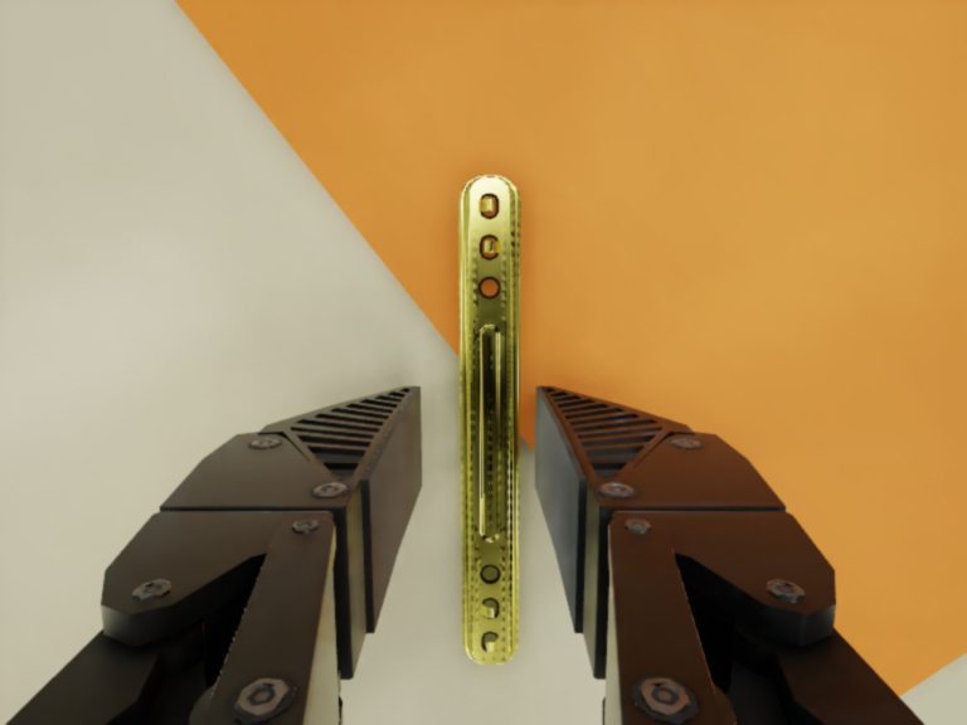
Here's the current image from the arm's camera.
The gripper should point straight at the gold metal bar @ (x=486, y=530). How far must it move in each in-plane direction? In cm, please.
0.2 centimetres to the right, 2.9 centimetres down
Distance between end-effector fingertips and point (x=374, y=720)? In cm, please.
approximately 9.7 centimetres
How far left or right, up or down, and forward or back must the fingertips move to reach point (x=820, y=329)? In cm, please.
9.3 centimetres to the right, 2.8 centimetres up, 0.9 centimetres forward
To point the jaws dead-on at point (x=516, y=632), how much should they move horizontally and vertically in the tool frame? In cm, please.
1.1 centimetres to the right, 6.1 centimetres down
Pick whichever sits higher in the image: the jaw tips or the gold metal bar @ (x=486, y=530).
the jaw tips
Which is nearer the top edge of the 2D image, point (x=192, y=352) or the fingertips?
point (x=192, y=352)
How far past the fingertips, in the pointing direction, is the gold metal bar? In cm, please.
approximately 0.7 centimetres
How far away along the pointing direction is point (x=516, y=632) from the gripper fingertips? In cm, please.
approximately 0.6 centimetres
